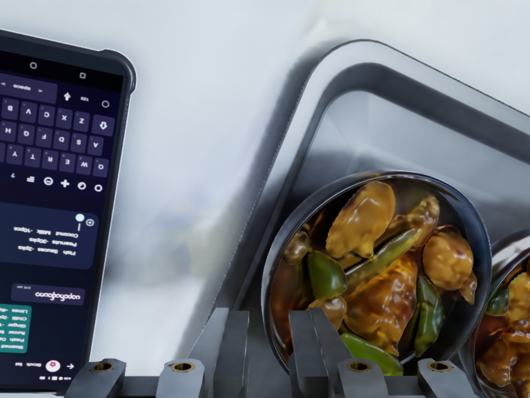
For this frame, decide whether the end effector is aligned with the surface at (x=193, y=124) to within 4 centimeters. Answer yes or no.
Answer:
no
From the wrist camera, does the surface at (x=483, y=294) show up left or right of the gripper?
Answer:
The answer is right.
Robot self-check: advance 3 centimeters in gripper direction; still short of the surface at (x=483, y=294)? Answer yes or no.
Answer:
yes
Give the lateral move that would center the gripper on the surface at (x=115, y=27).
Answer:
Around 6.4 centimeters left.
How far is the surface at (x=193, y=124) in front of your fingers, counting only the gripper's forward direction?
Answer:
The surface at (x=193, y=124) is 5.6 centimeters ahead.
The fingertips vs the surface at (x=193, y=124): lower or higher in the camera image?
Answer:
The fingertips are lower in the camera image.
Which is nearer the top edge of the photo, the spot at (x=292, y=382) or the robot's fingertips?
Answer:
The robot's fingertips are closer to the top edge than the spot at (x=292, y=382).
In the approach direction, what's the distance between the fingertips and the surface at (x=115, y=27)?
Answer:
About 3.9 centimeters, forward only.
